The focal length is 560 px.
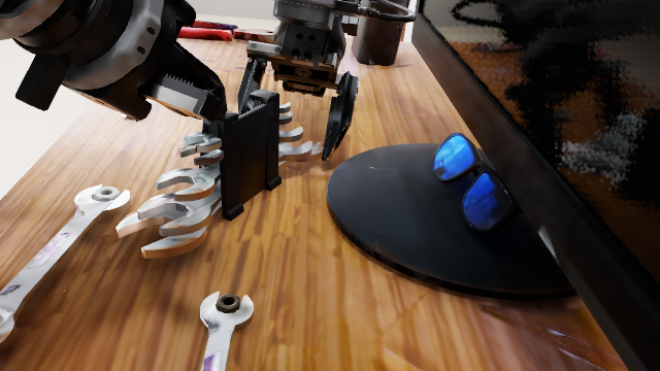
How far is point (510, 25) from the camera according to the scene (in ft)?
1.08

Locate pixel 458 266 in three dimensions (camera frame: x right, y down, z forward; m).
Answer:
(0.077, 0.048, 0.335)

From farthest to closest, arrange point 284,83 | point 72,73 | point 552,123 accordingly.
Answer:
point 284,83 > point 552,123 > point 72,73

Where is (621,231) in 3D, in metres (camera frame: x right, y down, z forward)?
(0.112, 0.018, 0.215)

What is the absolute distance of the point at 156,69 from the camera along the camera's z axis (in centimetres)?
25.4

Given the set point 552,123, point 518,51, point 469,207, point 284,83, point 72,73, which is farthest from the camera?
point 284,83

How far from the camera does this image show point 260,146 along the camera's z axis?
391 mm

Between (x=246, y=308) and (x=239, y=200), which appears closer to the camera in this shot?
(x=246, y=308)

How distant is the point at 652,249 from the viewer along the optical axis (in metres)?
0.20

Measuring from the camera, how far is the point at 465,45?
1.353ft

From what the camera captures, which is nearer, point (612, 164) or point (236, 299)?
point (612, 164)

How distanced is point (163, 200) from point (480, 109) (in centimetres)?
21.2

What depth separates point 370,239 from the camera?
35.3 cm

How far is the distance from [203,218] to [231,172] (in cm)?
4.0

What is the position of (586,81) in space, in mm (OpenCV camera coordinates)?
(111, -45, 244)

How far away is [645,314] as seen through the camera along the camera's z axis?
195 mm

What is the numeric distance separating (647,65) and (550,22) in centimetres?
8.6

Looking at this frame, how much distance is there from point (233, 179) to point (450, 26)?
0.22m

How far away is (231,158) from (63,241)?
110 mm

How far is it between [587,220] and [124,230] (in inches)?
9.97

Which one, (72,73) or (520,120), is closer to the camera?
(72,73)

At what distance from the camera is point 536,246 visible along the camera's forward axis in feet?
1.17

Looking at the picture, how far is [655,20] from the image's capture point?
19.9 cm
